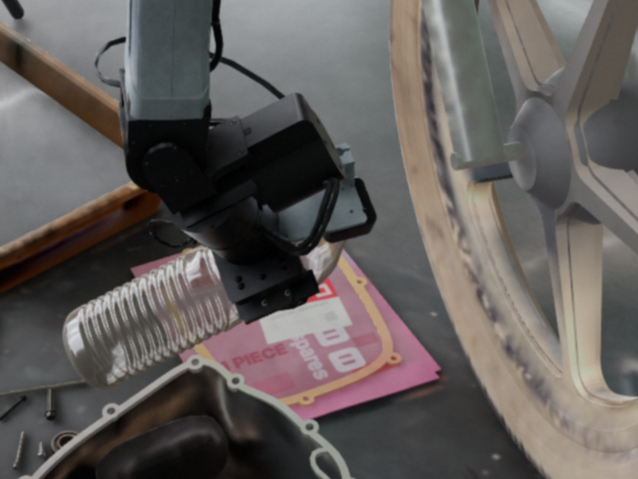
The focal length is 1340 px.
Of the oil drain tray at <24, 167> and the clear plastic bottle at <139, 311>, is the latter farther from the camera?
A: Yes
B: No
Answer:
B
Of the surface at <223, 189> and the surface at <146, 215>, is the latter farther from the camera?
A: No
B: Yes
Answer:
B
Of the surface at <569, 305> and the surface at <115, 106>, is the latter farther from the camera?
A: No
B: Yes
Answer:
B
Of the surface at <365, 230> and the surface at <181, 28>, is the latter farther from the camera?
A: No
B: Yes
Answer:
A
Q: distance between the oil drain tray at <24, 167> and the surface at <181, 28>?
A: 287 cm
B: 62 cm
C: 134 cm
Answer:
B
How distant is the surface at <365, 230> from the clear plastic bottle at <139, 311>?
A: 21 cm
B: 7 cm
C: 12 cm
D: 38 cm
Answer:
A
